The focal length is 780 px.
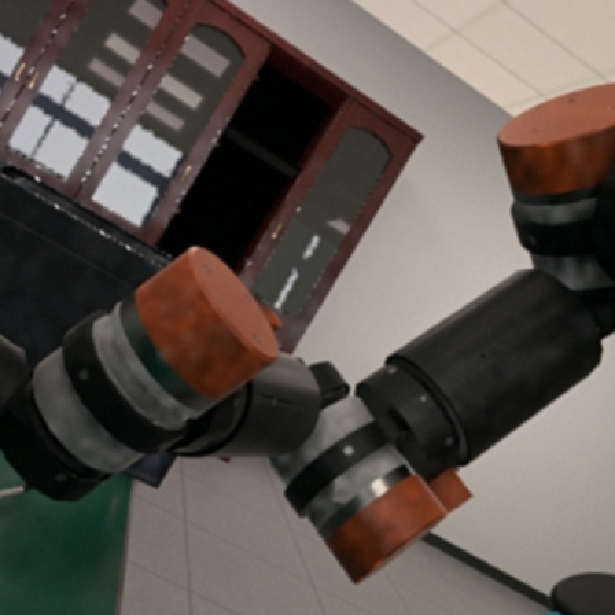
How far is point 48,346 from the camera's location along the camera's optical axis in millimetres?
664

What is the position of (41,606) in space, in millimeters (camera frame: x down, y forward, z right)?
(165, 426, -146)

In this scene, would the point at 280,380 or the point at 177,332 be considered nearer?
the point at 177,332

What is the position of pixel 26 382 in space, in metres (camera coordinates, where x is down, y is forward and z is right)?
(0.038, 0.392, -0.141)

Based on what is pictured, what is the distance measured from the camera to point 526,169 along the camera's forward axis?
0.614 m

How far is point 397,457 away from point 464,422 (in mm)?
57

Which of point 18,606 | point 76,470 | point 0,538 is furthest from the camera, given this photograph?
point 0,538

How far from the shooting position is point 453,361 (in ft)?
1.935

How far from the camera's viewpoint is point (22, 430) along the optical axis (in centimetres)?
37.0

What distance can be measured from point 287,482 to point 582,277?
0.289 metres

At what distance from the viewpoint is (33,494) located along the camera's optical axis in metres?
0.557

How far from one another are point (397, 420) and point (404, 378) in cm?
3.3

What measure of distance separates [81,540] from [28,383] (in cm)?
18.4

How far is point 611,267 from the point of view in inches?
22.86

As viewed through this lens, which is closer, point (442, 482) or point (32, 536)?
point (32, 536)

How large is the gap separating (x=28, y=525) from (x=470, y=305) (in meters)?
0.372

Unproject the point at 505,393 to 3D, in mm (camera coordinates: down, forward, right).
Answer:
(65, 590, 150)

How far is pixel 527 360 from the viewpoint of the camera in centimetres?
59.7

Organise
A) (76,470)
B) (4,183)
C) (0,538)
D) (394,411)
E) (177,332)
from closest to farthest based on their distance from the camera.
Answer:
(177,332) → (76,470) → (0,538) → (394,411) → (4,183)

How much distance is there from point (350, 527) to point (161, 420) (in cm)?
22.5

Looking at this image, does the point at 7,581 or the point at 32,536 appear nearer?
the point at 7,581

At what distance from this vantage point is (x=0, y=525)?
488 mm

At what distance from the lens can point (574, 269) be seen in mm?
634
